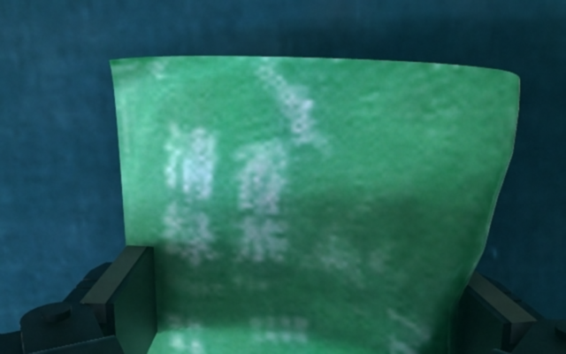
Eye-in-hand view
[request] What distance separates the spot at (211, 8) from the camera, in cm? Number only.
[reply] 16.8
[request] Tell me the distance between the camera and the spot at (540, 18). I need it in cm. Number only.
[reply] 16.8
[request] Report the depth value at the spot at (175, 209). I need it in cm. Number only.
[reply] 14.0
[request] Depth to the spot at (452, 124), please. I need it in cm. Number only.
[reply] 12.1
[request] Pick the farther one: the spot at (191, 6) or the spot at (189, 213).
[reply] spot at (191, 6)
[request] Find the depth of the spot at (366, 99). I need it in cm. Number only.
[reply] 12.7
